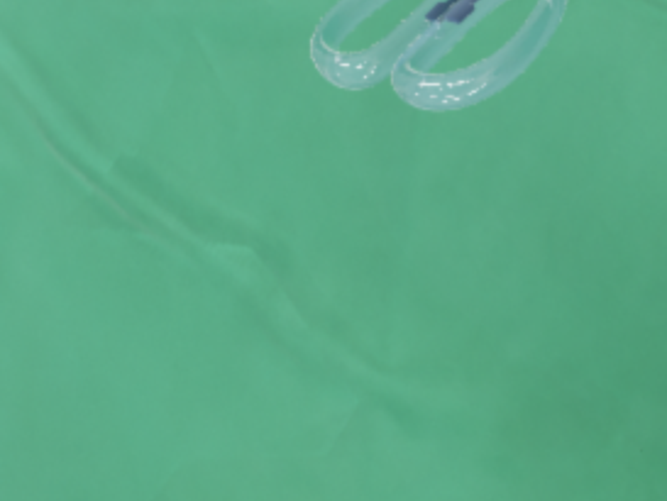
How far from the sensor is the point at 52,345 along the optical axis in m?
0.723

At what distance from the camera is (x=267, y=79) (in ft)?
2.011

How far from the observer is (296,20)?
600 millimetres

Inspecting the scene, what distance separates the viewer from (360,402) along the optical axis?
58.8 centimetres

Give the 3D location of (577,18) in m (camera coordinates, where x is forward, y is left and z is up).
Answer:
(0.505, -0.079, 0.075)

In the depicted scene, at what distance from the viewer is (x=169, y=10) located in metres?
0.645

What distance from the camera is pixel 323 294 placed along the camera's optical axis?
59.8 cm

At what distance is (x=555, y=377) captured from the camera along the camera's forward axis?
526mm

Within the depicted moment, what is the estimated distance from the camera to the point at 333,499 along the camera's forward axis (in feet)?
1.978

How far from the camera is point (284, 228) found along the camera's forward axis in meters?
0.614

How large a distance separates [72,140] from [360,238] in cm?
17.1

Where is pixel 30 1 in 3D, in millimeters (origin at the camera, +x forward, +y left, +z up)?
(716, 132, 110)

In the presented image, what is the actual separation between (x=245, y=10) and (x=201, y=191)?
7.6cm

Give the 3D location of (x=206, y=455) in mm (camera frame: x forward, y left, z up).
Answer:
(655, 51, -83)
